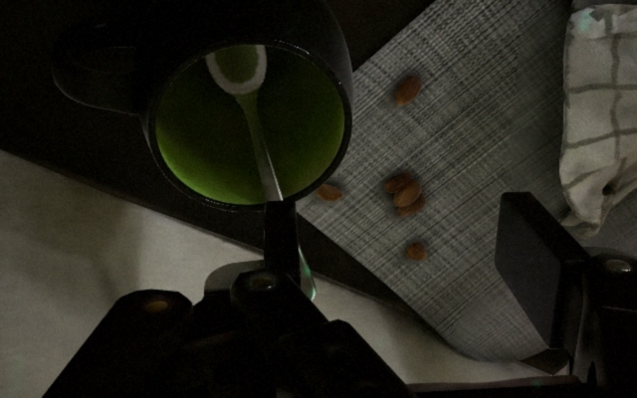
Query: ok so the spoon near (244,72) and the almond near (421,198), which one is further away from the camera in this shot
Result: The almond.
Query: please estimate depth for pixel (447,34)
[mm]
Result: 394mm.
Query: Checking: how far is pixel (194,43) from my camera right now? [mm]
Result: 265mm.
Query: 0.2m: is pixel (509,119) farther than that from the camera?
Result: Yes.
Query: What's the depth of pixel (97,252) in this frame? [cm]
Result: 38.6cm.
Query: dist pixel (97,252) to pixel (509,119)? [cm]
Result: 27.1cm.
